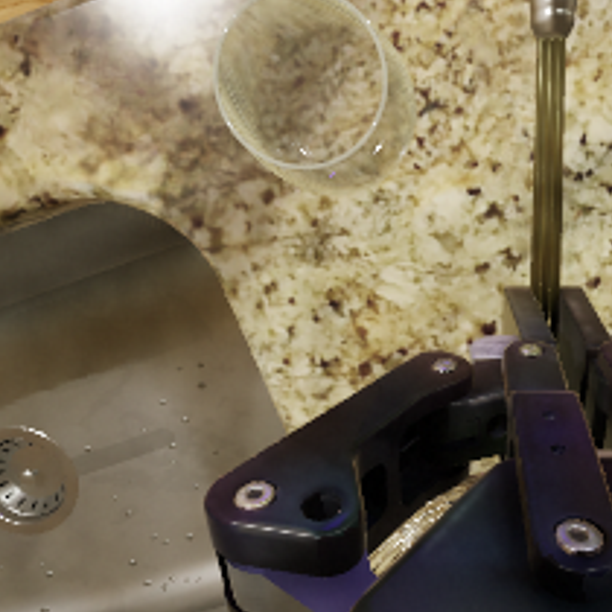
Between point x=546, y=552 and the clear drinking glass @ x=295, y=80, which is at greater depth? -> the clear drinking glass @ x=295, y=80
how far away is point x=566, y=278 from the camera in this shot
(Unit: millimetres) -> approx. 332 mm
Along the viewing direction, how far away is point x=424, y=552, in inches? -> approx. 3.1 in
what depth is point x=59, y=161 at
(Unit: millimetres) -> approx. 393 mm
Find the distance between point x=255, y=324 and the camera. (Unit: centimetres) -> approx. 38.0 cm
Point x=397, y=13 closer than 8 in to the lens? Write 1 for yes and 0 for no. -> 0
